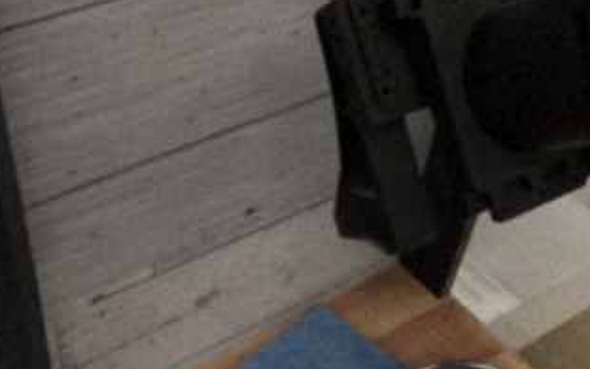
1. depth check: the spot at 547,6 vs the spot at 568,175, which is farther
The more distant is the spot at 568,175.
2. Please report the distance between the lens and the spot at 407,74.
The camera is 31.2 centimeters from the spot at 407,74.
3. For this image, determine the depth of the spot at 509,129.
About 29.3 centimeters from the camera.
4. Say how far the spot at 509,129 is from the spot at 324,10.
Just about 8.1 centimeters.
